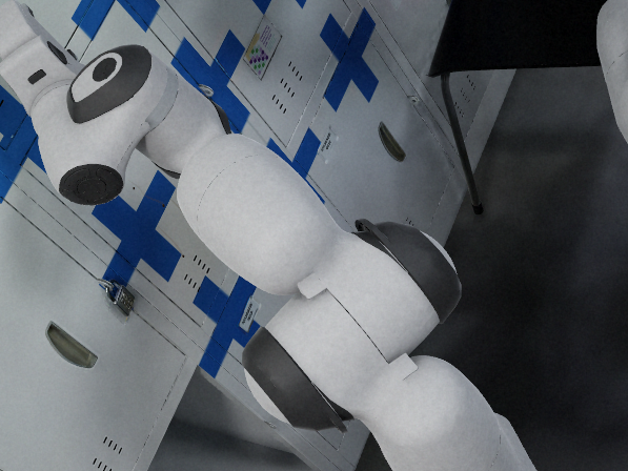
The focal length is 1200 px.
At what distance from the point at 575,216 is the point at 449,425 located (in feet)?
4.591

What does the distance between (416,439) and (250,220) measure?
0.240 m

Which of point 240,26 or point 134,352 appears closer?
point 134,352

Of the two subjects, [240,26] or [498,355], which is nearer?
[240,26]

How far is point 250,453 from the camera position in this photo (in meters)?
2.345

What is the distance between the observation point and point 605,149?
7.993 ft

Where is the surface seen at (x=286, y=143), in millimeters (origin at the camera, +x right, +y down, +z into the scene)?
(-46, -156, 2031)

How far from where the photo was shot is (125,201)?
1.738m

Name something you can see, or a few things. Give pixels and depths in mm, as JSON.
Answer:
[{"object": "locker door", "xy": [368, 139], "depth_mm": 2230}, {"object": "card", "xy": [260, 62], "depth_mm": 1949}]

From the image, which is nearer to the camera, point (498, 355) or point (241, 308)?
point (241, 308)

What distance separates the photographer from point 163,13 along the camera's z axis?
1.761 meters

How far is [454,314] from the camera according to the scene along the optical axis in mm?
2391

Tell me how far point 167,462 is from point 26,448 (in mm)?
820

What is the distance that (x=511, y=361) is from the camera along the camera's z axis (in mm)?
2275

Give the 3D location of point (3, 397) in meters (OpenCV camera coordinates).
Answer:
(-0.415, 0.218, 1.592)

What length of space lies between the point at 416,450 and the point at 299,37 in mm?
1104

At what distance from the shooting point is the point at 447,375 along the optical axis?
1.073 m

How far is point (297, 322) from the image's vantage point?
42.09 inches
